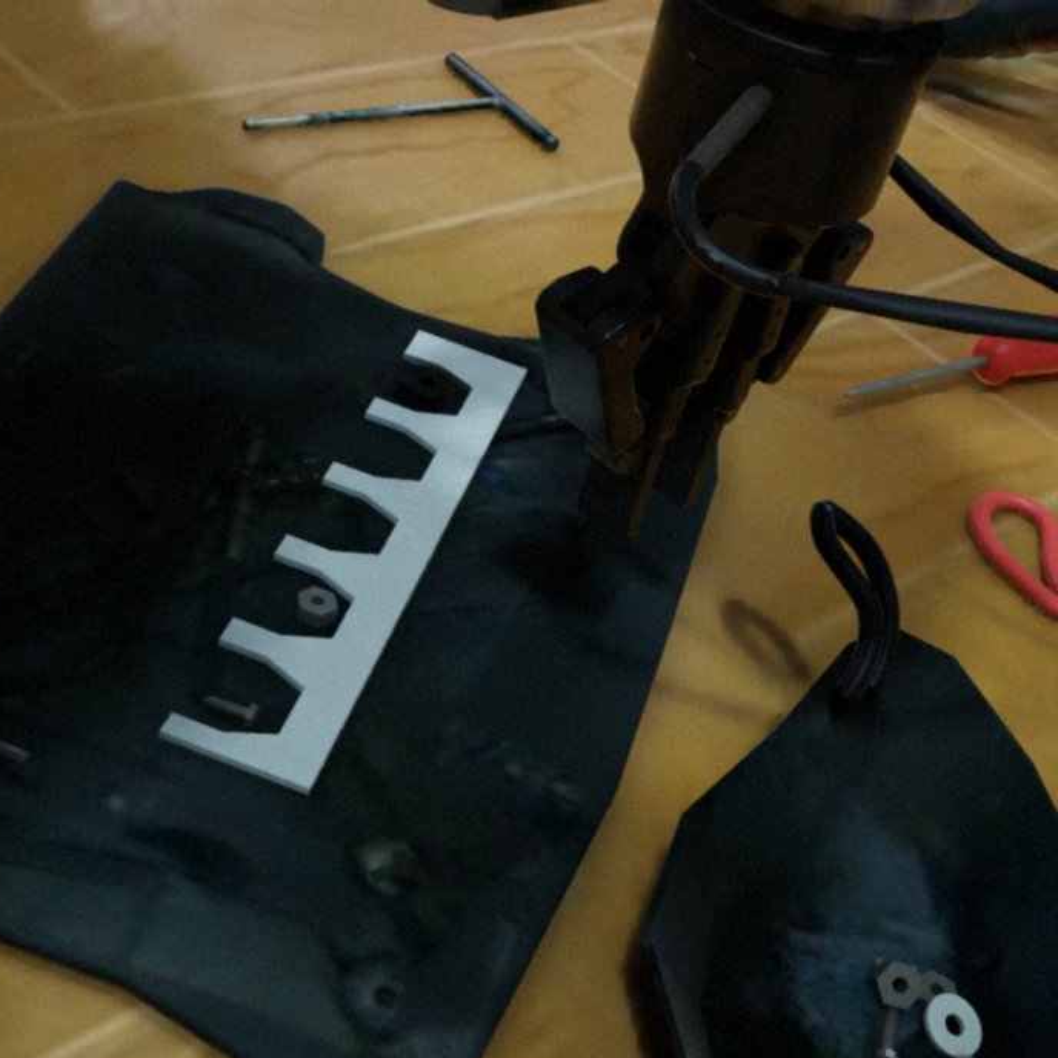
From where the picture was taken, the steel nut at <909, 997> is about 503mm away.
